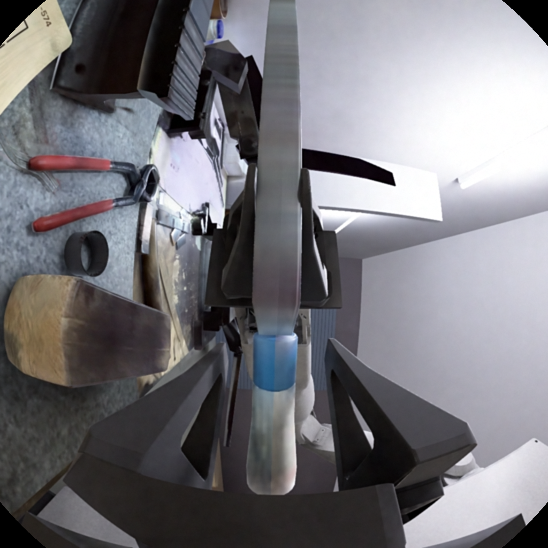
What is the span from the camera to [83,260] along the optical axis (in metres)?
0.191

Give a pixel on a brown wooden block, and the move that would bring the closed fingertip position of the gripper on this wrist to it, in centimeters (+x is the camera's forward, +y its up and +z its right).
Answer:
[53,344], offset (-2.1, -0.2, -12.1)

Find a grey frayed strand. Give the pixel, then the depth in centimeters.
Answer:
[21,158], 9.2 centimeters

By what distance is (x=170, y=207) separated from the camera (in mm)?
457

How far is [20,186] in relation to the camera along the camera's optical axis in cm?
10.2

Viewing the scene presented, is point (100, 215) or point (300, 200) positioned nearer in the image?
point (300, 200)

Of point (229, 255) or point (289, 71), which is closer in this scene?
point (289, 71)

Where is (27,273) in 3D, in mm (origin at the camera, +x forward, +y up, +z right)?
(119, 1, -187)

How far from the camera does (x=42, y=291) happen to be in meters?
0.100

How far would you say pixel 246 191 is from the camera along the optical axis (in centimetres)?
10.0

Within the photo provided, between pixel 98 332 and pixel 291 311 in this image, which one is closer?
pixel 291 311

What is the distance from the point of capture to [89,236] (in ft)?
0.634

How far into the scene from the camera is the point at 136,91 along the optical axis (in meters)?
0.138

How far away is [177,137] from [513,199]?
1.774 meters

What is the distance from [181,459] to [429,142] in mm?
1062

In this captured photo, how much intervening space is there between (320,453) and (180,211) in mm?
664

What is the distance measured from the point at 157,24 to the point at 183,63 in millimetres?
47

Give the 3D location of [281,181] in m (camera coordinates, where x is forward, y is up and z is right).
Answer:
(0.101, 0.040, 0.003)

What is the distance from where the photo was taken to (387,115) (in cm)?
62.2

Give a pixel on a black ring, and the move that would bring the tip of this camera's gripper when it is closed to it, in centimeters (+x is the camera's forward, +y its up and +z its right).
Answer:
[95, 240], offset (8.5, 7.0, -17.8)
